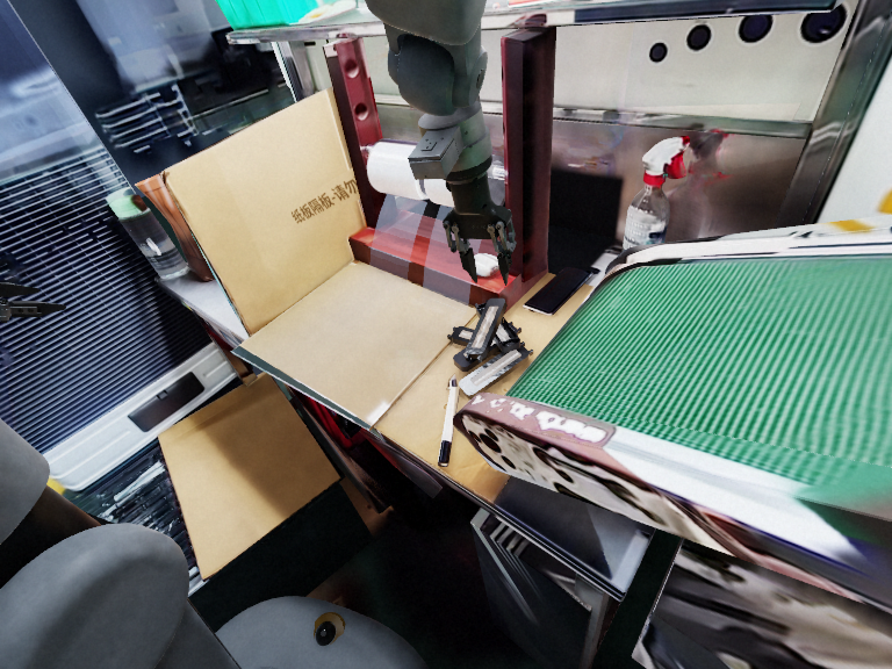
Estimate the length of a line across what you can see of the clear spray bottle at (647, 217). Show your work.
Actual size: about 6.4 cm
Opposite edges: (627, 215), (668, 220)
Size in the image = sqrt((668 - 627)^2 + (220 - 215)^2) = 41 px
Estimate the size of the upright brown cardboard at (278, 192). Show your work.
Actual size: about 32.3 cm
Opposite edges: (243, 127), (326, 280)
Size in the image = sqrt((326 - 243)^2 + (280 - 127)^2) = 174 px
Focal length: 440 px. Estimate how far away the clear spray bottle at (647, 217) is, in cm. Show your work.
Distance from the camera = focal length * actual size / size in the image = 440 * 6.4 / 41 = 68.7 cm
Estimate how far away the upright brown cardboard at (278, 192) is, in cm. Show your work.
Distance from the camera = focal length * actual size / size in the image = 440 * 32.3 / 174 = 81.7 cm
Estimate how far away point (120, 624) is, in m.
0.327
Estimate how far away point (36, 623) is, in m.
0.280
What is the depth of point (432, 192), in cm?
74.9
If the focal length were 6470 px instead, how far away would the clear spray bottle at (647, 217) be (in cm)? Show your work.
Distance from the camera = focal length * actual size / size in the image = 6470 * 6.4 / 41 = 1010.0 cm
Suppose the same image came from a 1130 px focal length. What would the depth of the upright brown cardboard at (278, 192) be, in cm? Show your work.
Distance from the camera = focal length * actual size / size in the image = 1130 * 32.3 / 174 = 209.8 cm
